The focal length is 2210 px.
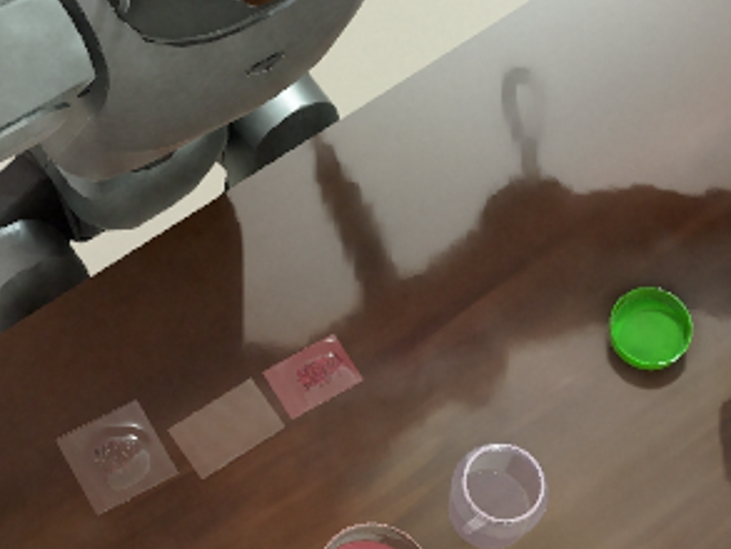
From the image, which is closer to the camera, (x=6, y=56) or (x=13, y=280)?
(x=6, y=56)

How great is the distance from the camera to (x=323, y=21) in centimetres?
128.9

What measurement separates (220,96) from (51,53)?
0.117 meters

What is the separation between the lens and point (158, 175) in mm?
1570

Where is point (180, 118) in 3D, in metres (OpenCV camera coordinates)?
(-0.107, -0.090, 1.280)

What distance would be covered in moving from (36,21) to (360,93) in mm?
1240

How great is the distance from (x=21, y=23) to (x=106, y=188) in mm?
360

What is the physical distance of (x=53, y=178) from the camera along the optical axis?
157.0 cm

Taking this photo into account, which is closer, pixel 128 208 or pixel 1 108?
pixel 1 108

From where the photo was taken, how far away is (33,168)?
1598 millimetres

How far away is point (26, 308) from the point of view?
157.3 cm

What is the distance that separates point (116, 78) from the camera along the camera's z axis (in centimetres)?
122.2

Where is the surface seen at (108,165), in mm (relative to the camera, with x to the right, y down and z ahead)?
(-161, -68, 1382)

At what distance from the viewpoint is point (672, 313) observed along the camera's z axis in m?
1.538

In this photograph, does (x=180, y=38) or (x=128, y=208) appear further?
(x=128, y=208)

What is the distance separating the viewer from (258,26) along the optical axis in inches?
49.10

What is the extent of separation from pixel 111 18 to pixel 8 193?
0.401m
